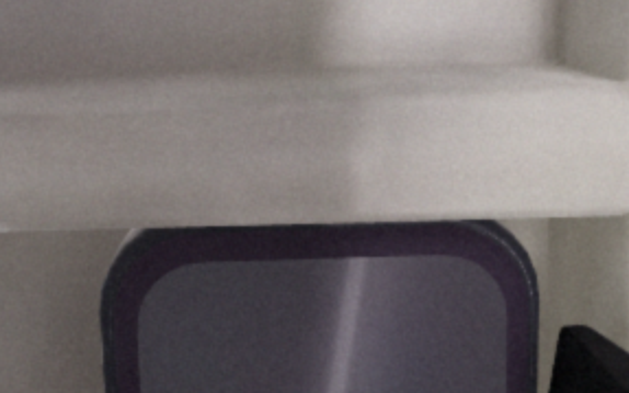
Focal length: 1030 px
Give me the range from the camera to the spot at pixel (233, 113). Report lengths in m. 0.105 meters
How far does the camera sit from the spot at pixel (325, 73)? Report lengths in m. 0.122 meters
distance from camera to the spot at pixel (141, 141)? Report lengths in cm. 10.4 centimeters
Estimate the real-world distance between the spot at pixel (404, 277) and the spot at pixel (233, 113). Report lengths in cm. 2.7 centimeters
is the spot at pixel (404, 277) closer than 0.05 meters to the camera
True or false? false
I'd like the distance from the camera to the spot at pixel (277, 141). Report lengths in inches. 4.1 inches
